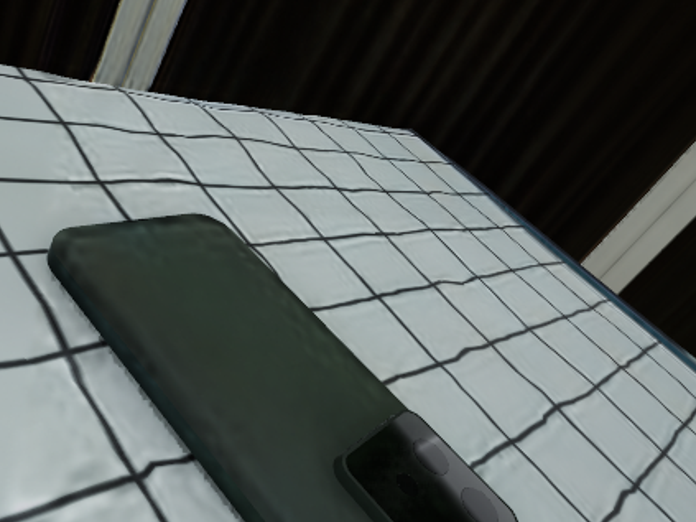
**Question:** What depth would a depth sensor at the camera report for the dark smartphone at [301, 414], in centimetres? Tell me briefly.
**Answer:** Roughly 17.0 centimetres.

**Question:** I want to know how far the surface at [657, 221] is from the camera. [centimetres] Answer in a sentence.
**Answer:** It's roughly 64.6 centimetres from the lens.

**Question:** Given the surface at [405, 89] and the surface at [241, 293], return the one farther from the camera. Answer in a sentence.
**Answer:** The surface at [405, 89] is the more distant one.

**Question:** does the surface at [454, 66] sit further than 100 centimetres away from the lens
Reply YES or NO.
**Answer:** NO

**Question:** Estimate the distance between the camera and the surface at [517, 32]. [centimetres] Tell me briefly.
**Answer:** Approximately 51.2 centimetres.

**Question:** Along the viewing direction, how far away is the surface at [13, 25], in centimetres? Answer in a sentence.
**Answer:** The depth is 46.0 centimetres.

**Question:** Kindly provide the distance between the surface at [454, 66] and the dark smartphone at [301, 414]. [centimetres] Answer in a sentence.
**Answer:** I get 41.5 centimetres.

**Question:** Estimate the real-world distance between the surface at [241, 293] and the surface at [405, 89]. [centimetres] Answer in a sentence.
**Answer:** That's roughly 37.0 centimetres.

